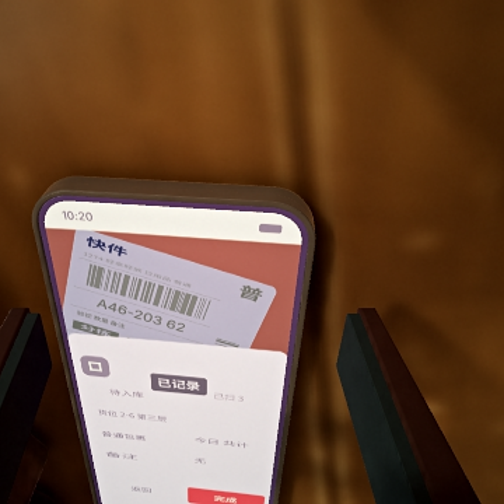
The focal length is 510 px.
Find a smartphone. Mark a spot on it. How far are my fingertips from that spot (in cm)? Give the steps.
Where the fingertips would meet: at (194, 307), depth: about 14.4 cm
Smartphone: at (118, 254), depth: about 14.4 cm
Ahead = object depth - fingertip depth = 14.4 - 14.4 = 0.0 cm
Right of the fingertips: about -2.2 cm
Down from the fingertips: about -1.5 cm
Distance = sqrt(ahead^2 + right^2 + down^2) = sqrt(0.0^2 + (-2.2)^2 + (-1.5)^2) = 2.7 cm
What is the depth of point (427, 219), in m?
0.138
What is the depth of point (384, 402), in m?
0.104
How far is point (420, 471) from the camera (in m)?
0.091
